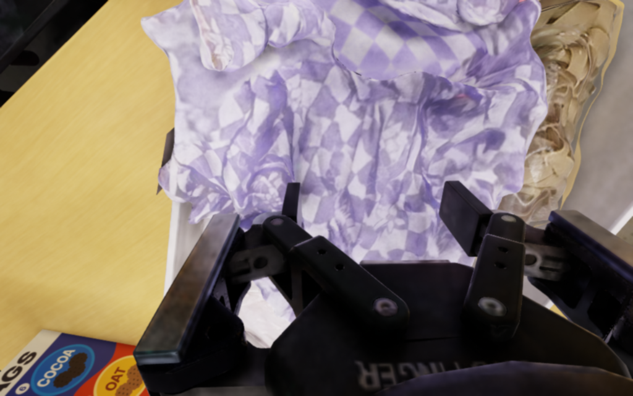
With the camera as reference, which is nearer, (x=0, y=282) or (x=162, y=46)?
(x=162, y=46)

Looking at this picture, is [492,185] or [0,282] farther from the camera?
[0,282]

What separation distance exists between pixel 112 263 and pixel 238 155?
1.228 ft

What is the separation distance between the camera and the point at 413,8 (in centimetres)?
14.5

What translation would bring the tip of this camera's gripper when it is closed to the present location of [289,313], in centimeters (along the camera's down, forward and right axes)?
(7.8, 2.3, -4.7)

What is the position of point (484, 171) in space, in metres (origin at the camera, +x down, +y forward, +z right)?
(-0.015, 0.175, 0.098)

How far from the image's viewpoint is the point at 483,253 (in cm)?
9.1

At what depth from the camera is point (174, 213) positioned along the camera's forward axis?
0.202m

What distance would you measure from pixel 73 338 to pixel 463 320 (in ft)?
2.065

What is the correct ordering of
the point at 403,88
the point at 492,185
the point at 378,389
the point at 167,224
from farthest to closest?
the point at 167,224 → the point at 492,185 → the point at 403,88 → the point at 378,389

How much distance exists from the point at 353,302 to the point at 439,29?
150 mm

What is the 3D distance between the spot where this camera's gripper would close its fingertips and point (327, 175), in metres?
0.025

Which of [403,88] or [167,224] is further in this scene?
[167,224]

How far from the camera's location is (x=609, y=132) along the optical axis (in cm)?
21.7

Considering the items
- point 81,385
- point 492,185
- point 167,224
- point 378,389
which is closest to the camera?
point 378,389

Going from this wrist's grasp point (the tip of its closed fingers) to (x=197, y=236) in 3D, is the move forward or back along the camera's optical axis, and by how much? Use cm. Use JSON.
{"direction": "forward", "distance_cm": 9.0}

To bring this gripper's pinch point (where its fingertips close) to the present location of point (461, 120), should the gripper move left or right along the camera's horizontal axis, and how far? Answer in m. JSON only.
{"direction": "right", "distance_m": 0.050}

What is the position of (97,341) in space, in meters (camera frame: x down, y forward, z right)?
(0.236, 0.493, -0.359)

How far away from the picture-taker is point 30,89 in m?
0.327

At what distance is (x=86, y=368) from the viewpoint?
1.492 feet

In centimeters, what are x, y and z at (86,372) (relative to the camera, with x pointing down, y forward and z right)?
(26.1, 45.1, -34.4)

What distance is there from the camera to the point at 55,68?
317 millimetres

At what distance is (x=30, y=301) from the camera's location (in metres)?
0.464

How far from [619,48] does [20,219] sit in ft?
2.165

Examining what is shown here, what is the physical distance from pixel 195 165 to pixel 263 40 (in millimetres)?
86

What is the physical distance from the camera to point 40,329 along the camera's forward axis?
1.610 ft
